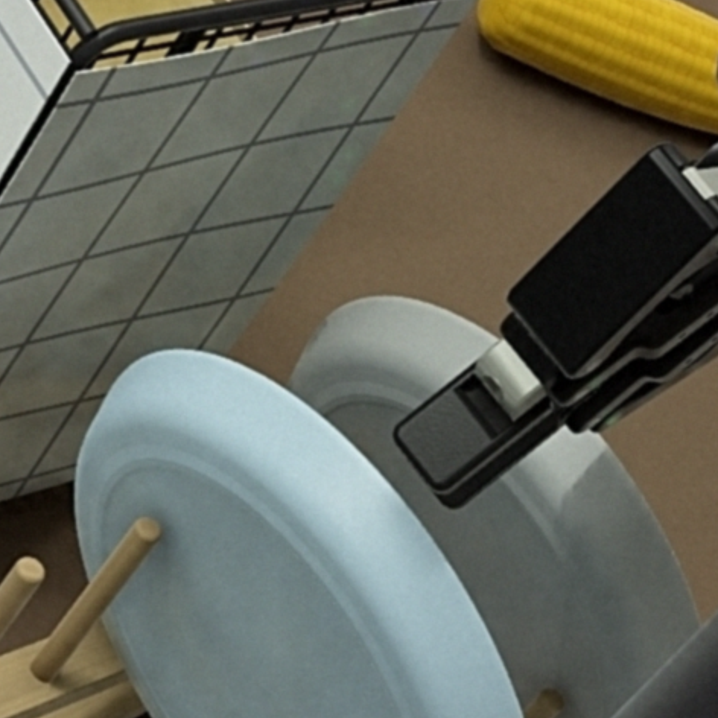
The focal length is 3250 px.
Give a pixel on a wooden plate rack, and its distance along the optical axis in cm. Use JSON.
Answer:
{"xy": [61, 679], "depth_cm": 97.0}

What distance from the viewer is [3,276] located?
0.945 m

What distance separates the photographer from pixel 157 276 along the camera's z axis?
101.2 centimetres

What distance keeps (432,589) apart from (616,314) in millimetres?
99

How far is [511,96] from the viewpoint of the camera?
1.362 metres

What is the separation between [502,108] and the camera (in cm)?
135.4

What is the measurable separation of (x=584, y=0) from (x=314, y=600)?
53.0 cm

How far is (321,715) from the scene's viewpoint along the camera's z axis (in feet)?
2.954

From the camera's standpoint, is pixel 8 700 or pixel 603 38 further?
pixel 603 38

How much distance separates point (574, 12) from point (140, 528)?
0.493 m

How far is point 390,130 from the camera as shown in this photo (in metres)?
1.310

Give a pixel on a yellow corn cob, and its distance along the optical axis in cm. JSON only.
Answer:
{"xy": [659, 76], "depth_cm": 136.3}

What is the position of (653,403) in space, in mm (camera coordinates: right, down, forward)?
(116, 18, 1283)

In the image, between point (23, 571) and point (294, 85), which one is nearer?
point (23, 571)

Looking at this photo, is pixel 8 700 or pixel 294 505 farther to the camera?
pixel 8 700

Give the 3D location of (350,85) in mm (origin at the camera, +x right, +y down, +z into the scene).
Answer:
(-3, -82, 977)

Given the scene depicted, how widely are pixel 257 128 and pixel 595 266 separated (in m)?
0.195

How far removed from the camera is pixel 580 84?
136.9 cm

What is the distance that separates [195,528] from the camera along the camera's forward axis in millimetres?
905
